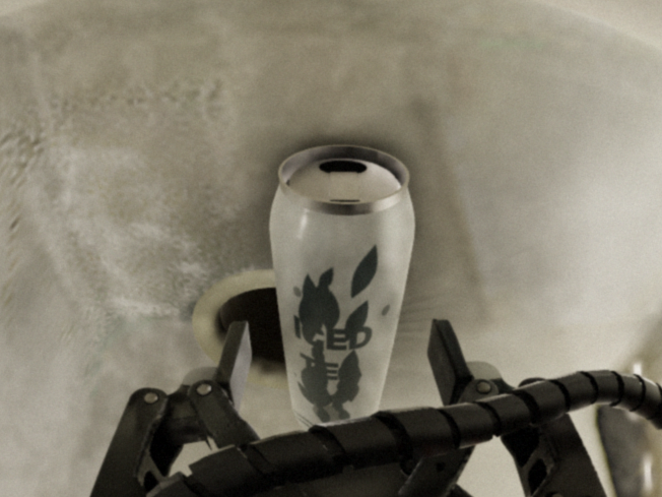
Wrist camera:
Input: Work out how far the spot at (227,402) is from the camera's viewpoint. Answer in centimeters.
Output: Approx. 10.9 cm
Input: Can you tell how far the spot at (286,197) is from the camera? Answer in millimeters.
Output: Approx. 112 mm
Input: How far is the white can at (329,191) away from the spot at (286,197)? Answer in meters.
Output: Approx. 0.013 m
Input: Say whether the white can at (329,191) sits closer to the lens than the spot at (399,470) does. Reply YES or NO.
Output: NO
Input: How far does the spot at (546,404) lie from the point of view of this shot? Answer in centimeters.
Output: Approx. 7.9 cm
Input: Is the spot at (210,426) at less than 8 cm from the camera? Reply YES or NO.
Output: NO
